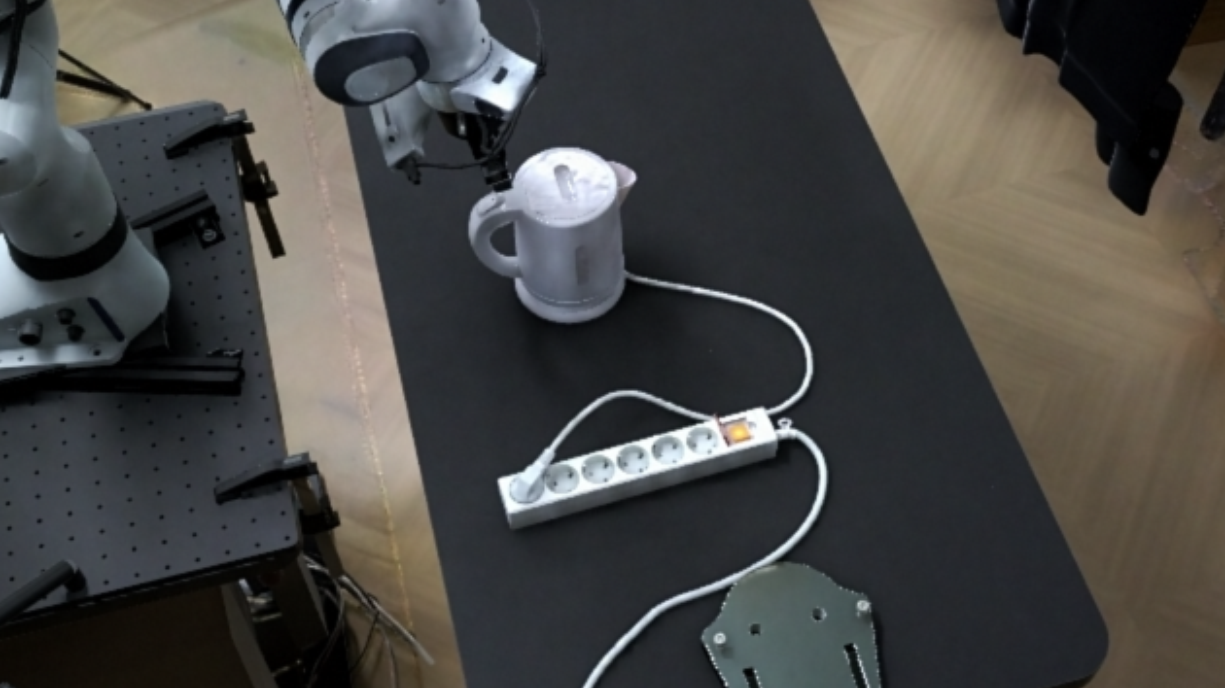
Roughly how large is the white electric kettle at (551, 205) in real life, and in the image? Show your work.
Real span ≈ 19.1 cm
Edges: (539, 301), (559, 147)
Span in pixels = sqrt((559 - 539)^2 + (301 - 147)^2) = 155 px
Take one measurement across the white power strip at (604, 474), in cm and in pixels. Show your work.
Real span ≈ 35.1 cm
Edges: (503, 503), (791, 422)
Span in pixels = sqrt((791 - 503)^2 + (503 - 422)^2) = 299 px
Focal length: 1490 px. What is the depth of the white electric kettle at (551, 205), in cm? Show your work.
Depth = focal length * real span / span in pixels = 1490 * 19.1 / 155 = 183.6 cm
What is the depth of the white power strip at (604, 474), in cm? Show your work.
Depth = focal length * real span / span in pixels = 1490 * 35.1 / 299 = 174.9 cm
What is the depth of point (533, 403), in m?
1.787
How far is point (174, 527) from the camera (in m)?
1.527
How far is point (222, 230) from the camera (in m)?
1.751
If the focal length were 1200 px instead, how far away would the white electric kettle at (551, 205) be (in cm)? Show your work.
Depth = focal length * real span / span in pixels = 1200 * 19.1 / 155 = 147.9 cm
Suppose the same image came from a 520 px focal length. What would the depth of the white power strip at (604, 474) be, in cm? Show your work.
Depth = focal length * real span / span in pixels = 520 * 35.1 / 299 = 61.0 cm
